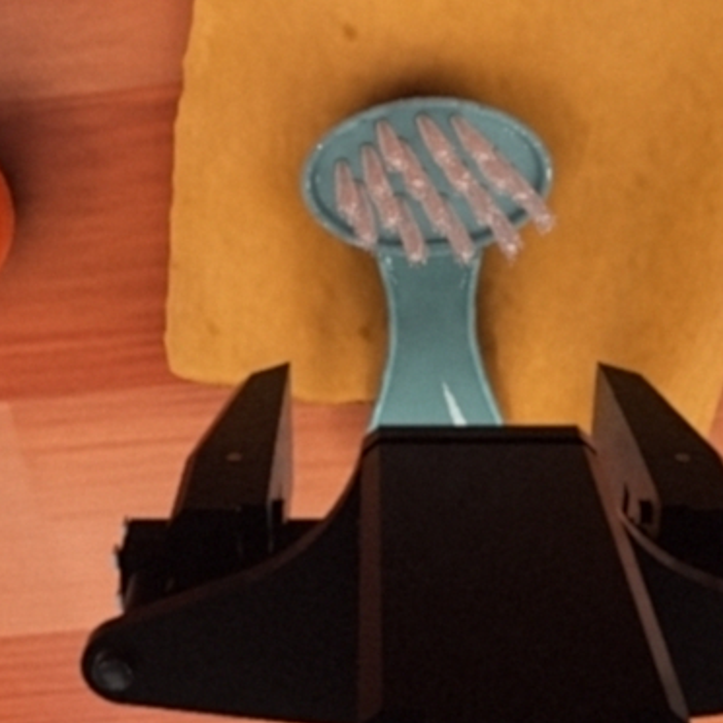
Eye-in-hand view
Along the viewing direction, how far away is the teal brush at x=413, y=150? (in cm) Leave out the unit.
=> 19.7
Depth-wise, which is further back, the spot at x=552, y=436 or the spot at x=263, y=411?
=> spot at x=263, y=411
I need the actual distance from the teal brush at x=413, y=150 to the spot at x=325, y=309, not the on-screen one. (in cm) Leave out the unit.
=> 4.1
